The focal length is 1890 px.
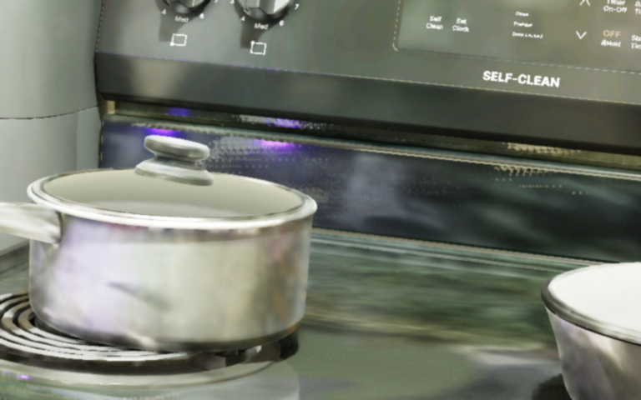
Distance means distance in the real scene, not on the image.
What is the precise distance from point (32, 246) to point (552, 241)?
0.518 meters

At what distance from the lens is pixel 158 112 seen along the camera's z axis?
1.710 meters

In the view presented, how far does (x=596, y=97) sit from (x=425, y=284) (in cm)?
21.1

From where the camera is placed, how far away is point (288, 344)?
1307mm

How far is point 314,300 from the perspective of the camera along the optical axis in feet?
4.743

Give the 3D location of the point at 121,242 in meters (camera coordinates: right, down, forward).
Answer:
(-0.126, 0.027, 1.196)

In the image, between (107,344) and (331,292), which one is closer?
(107,344)

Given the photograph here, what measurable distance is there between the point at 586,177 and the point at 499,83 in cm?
10.8

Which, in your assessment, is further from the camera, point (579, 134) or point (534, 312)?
point (579, 134)

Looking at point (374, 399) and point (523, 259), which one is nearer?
point (374, 399)

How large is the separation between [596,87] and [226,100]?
32.4 centimetres

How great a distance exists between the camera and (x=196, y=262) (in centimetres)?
119.7

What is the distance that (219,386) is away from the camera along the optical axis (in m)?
1.192

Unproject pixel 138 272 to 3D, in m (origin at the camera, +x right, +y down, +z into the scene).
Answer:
(-0.115, 0.046, 1.197)

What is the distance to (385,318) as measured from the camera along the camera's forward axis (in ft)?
4.601

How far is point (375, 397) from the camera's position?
3.910ft

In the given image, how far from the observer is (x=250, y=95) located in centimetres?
164.1
